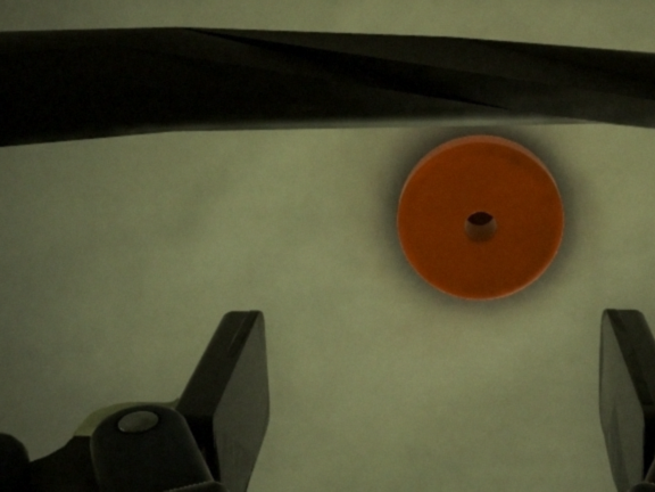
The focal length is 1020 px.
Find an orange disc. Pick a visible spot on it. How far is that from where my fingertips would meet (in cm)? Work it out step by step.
Where the fingertips would meet: at (433, 354), depth ~ 17.6 cm
Orange disc: at (488, 252), depth ~ 22.6 cm
Forward = object depth - fingertip depth = 22.6 - 17.6 = 5.0 cm
Right of the fingertips ~ 1.2 cm
Down from the fingertips ~ -1.7 cm
Distance = sqrt(forward**2 + right**2 + down**2) = sqrt(5.0**2 + 1.2**2 + (-1.7)**2) = 5.4 cm
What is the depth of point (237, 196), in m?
0.234
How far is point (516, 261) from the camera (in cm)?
22.7
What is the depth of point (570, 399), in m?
0.252
